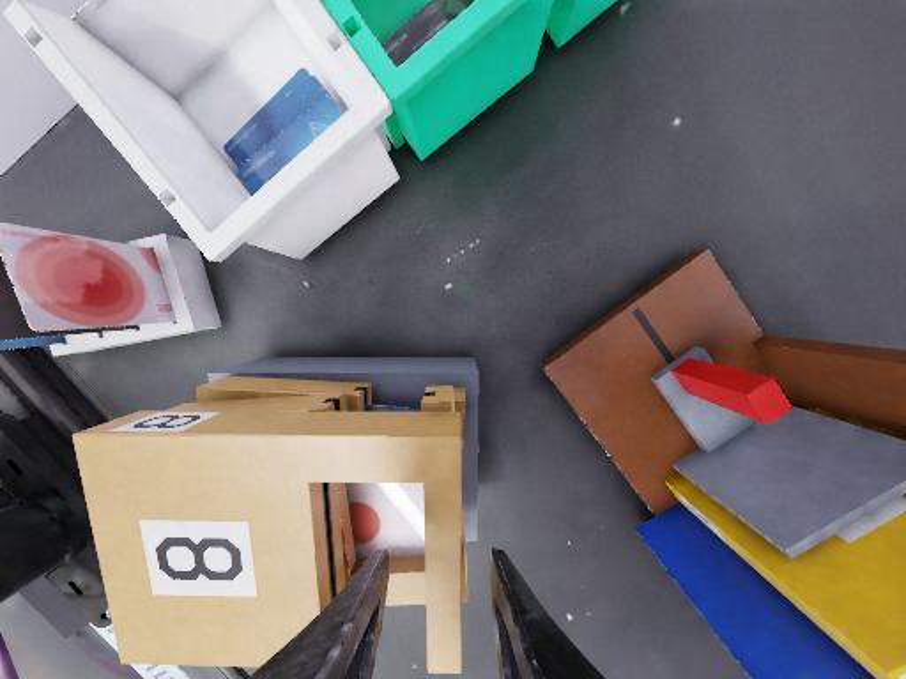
the blue volume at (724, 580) offset from fingertips: 17.7 centimetres right / 7.1 centimetres down / 5.3 centimetres forward
wrist-cam gripper alignment to the tan box at (190, 589): 10.8 centimetres left / 2.0 centimetres down
the red patterned card at (55, 301) L/R of the gripper: left
